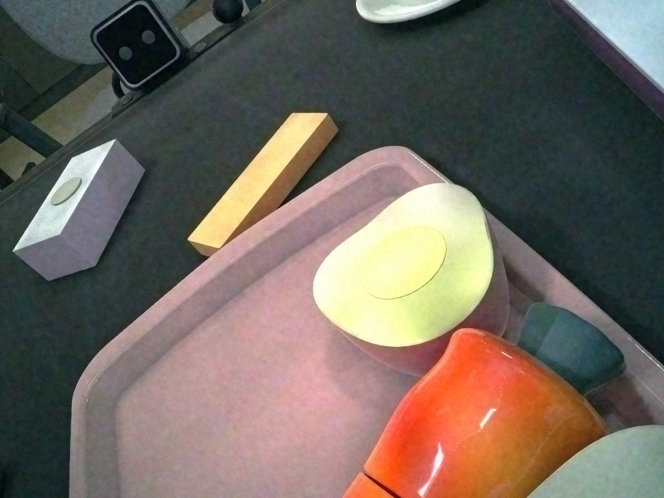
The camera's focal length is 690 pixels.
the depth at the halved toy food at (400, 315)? 6.2 in
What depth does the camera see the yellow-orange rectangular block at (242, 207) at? 10.8 in
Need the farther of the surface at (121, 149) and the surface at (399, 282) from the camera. the surface at (121, 149)
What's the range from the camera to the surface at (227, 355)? 9.1 in
